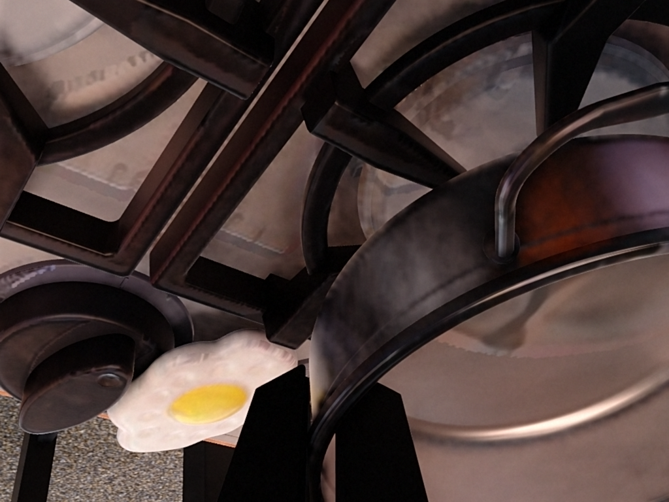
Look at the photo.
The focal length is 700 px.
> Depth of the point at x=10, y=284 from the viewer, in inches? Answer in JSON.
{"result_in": 6.8}
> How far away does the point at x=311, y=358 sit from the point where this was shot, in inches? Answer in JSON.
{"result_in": 4.7}
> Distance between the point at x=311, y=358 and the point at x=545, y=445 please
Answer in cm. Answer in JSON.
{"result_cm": 7.2}
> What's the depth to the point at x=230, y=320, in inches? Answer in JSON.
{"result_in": 7.8}
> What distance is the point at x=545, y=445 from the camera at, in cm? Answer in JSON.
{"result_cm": 16.2}
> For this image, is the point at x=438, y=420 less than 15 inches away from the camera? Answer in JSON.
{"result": true}
